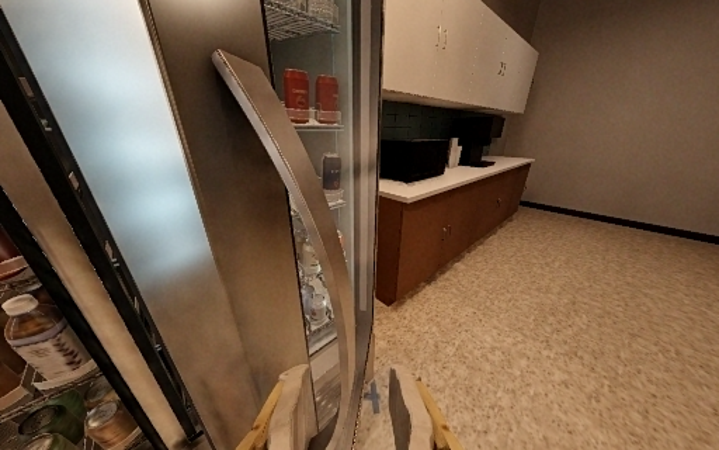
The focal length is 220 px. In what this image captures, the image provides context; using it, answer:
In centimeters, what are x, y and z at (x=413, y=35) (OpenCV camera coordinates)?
(33.1, -115.8, 135.7)

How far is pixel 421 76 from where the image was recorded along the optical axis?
1513 millimetres

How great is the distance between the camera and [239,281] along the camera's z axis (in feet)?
0.324

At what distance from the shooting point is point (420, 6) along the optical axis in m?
1.328

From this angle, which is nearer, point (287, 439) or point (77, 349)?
point (287, 439)

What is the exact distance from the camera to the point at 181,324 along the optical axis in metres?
0.109

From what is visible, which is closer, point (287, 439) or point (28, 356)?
point (287, 439)

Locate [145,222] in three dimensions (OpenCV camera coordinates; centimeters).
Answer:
(-8.4, -0.1, 8.7)

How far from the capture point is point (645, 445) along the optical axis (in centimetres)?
97.4

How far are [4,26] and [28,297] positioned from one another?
1.871 ft

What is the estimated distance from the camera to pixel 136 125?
0.231 ft

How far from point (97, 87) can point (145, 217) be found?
4.3 centimetres

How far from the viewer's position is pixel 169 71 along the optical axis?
2.50 inches

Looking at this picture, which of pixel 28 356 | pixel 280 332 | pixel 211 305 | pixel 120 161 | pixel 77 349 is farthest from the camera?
pixel 77 349

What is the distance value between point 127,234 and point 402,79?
64.63 inches

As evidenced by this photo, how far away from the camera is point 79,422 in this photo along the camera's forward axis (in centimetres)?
54.1

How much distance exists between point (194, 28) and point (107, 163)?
56 mm
